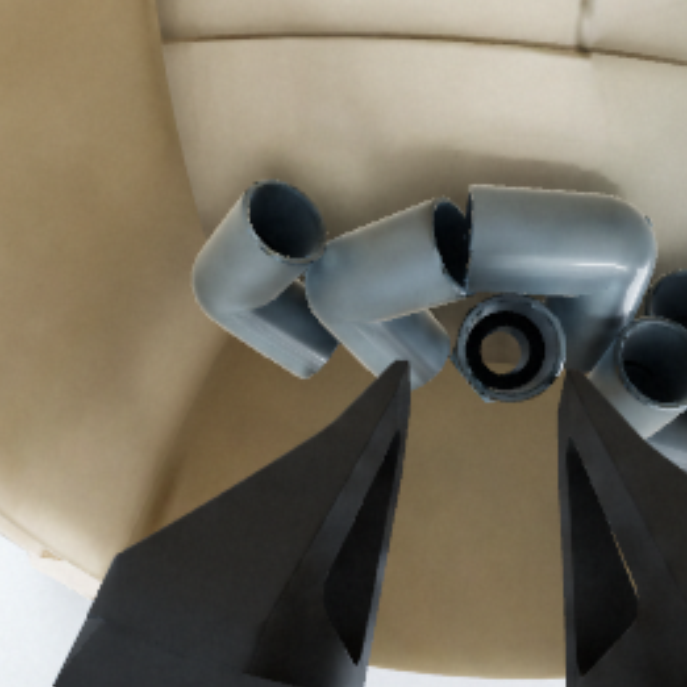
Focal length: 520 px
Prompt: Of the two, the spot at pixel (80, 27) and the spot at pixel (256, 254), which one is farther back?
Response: I think the spot at pixel (256, 254).

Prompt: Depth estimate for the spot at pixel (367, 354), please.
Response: Its depth is about 5.6 inches.

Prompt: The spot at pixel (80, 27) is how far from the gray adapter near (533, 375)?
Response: I'd say 5.4 inches.

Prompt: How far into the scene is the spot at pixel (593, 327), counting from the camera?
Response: 4.5 inches, roughly.

